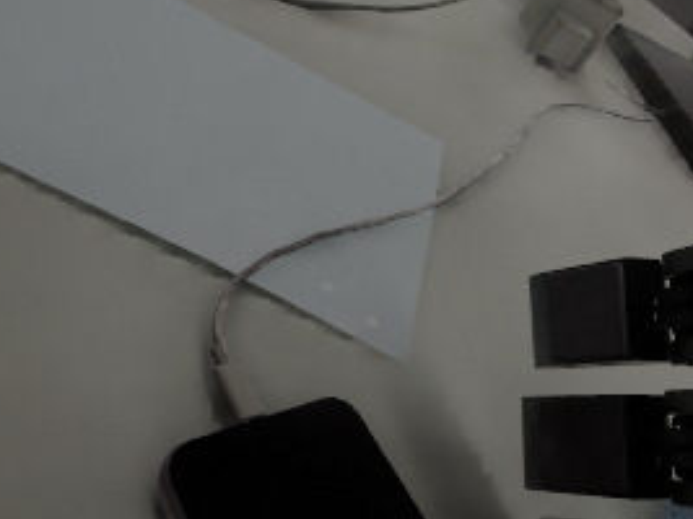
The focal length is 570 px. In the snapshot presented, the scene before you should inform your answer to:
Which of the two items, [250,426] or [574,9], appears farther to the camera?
[574,9]

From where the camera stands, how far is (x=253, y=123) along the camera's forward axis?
0.317 m

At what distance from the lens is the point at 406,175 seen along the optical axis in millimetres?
347

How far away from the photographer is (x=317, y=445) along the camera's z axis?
0.169 m

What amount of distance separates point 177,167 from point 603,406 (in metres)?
0.197

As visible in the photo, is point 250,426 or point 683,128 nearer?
point 250,426

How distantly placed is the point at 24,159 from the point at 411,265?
0.176 meters

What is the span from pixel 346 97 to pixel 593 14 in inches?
14.25

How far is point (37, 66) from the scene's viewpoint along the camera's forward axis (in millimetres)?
269

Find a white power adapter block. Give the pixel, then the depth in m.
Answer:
(580, 22), 0.636 m

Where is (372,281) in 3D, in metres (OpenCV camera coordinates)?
(0.010, 0.013, 0.264)

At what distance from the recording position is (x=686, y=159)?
62.0 centimetres

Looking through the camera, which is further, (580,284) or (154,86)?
(154,86)

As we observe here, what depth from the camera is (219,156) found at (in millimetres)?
281

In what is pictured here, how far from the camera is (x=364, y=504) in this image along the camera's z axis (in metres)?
0.161

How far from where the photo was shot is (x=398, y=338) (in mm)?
245

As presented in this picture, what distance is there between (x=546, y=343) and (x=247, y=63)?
264 mm

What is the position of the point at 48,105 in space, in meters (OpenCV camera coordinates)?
(-0.134, -0.066, 0.252)

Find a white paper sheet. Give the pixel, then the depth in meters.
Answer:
(1, 48), 0.266 meters
